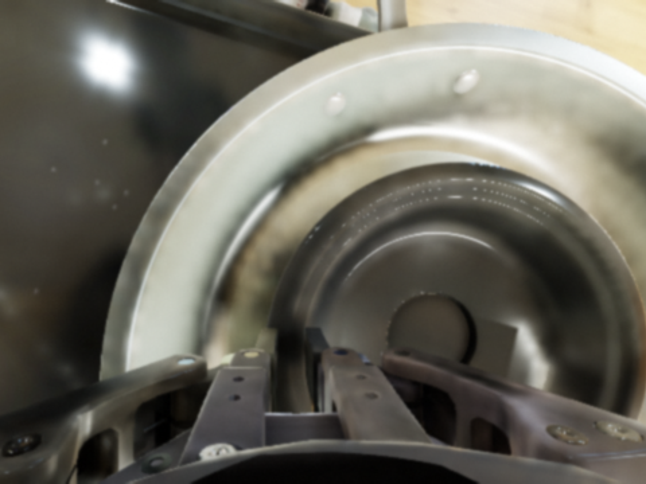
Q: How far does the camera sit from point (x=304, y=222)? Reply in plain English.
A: Around 18.5 cm.
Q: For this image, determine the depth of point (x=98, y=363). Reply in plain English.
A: Maybe 17.5 cm.
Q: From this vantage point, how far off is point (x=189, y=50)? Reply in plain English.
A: I'd say 19.2 cm.
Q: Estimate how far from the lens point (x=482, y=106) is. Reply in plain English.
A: 19.2 cm, roughly.
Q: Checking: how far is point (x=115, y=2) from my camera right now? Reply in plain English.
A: Point (x=115, y=2) sits about 18.4 cm away.
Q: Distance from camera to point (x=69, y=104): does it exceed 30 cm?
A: No
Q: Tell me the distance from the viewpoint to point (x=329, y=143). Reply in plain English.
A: Roughly 18.1 cm from the viewpoint.
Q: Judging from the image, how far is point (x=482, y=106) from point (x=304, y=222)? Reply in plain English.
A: Looks like 11.5 cm.
